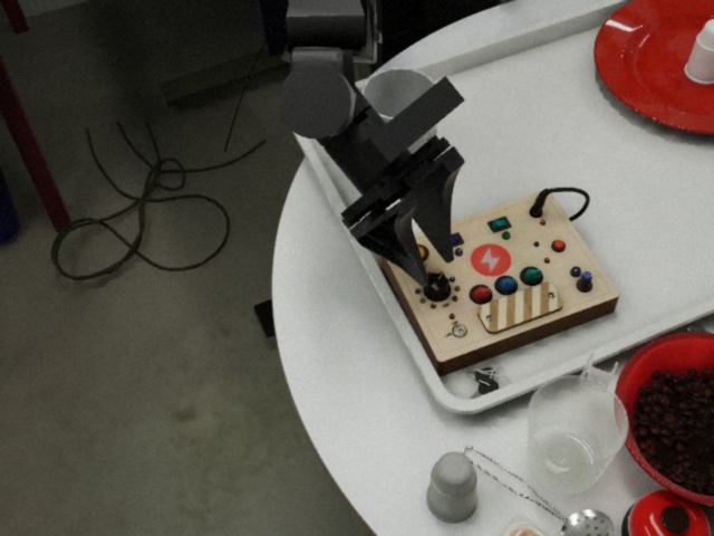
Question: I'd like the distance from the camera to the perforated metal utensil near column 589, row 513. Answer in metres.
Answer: 0.781m

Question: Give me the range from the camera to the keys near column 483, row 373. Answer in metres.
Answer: 0.858m

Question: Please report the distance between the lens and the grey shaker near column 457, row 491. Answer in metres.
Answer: 0.746m

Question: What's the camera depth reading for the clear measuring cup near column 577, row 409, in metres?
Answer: 0.805m

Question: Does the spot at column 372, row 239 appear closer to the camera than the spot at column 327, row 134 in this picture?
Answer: nope

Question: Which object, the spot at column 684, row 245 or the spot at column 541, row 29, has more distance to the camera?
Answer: the spot at column 541, row 29

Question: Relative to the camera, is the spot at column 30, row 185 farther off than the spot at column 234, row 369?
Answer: yep

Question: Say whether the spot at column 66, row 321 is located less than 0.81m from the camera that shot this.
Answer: nope

